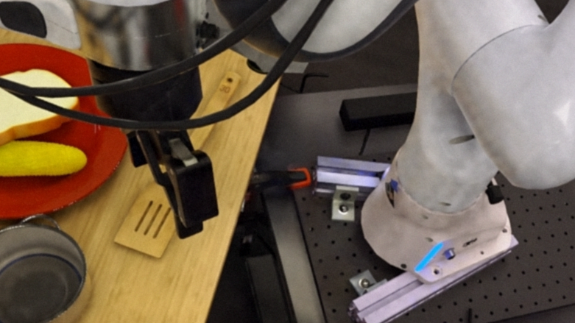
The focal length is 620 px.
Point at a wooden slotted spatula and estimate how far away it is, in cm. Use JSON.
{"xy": [143, 246], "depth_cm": 74.6}
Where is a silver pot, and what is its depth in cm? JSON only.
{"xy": [37, 281], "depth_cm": 70.3}
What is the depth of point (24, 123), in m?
0.72
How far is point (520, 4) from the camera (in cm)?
56.2
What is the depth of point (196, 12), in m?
0.39
